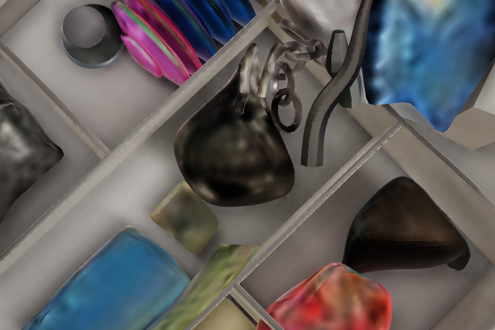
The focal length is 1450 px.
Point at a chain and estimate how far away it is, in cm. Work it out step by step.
Location: (297, 35)
Edges: (280, 131), (304, 34)
Apparent span = √((304 - 280)² + (131 - 34)²) = 100 px
Physical span ≈ 2.5 cm
Distance = focal length · physical span / apparent span = 1450 · 2.5 / 100 = 36.2 cm
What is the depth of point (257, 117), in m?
0.361
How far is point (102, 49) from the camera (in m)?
0.385
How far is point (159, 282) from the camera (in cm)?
36.4
